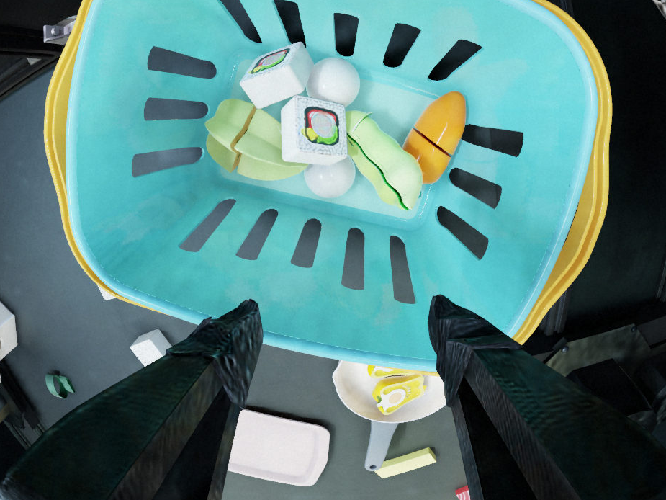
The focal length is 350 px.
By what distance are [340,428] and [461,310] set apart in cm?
33.9

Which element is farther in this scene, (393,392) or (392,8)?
(393,392)

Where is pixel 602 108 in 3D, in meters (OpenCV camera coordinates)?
(0.121, -0.062, 0.112)

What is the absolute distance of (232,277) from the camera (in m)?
0.185

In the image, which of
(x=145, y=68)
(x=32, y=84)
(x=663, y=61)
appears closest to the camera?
(x=145, y=68)

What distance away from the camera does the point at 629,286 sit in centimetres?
27.8

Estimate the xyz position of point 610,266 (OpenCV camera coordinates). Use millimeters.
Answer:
(281, 20, 271)

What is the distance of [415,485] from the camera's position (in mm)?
411

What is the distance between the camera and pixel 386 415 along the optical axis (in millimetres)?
320

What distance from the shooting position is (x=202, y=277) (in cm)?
18.0

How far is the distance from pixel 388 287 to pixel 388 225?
0.073 meters

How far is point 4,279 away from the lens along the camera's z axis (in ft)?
1.091

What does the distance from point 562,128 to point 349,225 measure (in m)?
0.162

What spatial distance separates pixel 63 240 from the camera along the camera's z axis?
299mm

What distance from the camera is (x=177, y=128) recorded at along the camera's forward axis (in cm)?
20.4

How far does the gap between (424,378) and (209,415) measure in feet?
0.951

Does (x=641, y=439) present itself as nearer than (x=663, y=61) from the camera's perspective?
Yes

